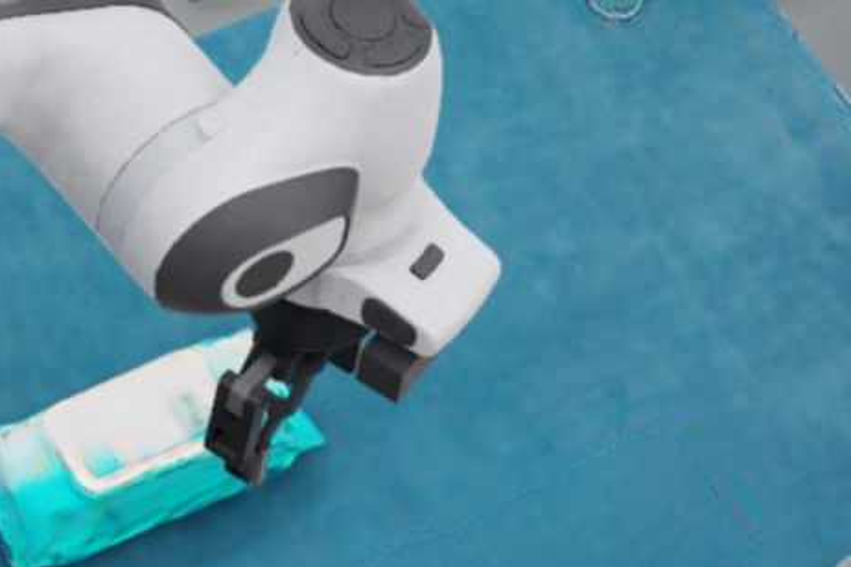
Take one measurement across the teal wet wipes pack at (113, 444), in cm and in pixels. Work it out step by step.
Actual size ≈ 9.0 cm
Opposite edges: (91, 388), (148, 528)
Size in the image = √((148 − 91)² + (528 − 388)²) = 151 px
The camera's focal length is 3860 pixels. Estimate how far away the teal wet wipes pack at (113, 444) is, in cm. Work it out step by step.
Depth = focal length × actual size ÷ size in the image = 3860 × 9.0 ÷ 151 = 230.1 cm
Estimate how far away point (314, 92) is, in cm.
178.4
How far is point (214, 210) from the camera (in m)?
1.78
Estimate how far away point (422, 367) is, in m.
1.93
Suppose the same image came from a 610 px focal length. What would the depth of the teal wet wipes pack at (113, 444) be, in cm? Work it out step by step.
Depth = focal length × actual size ÷ size in the image = 610 × 9.0 ÷ 151 = 36.4 cm
